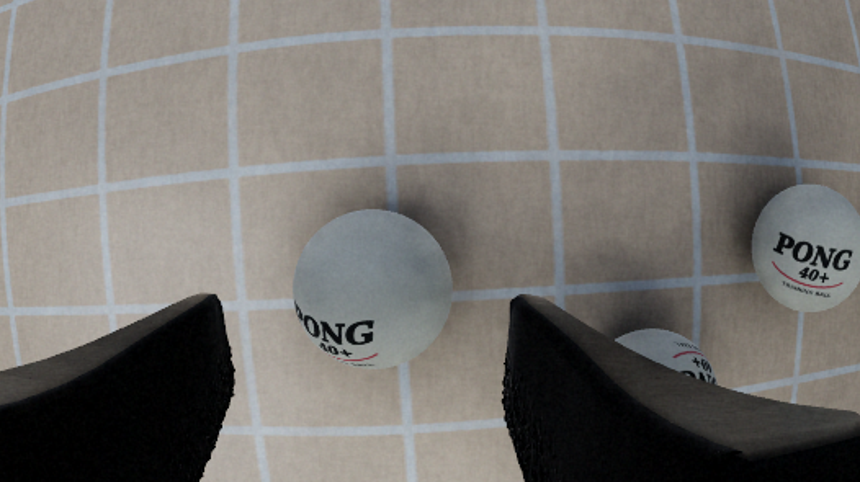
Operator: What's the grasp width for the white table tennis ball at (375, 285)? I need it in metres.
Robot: 0.038 m.
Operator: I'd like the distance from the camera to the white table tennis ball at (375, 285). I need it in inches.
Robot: 4.3 in.
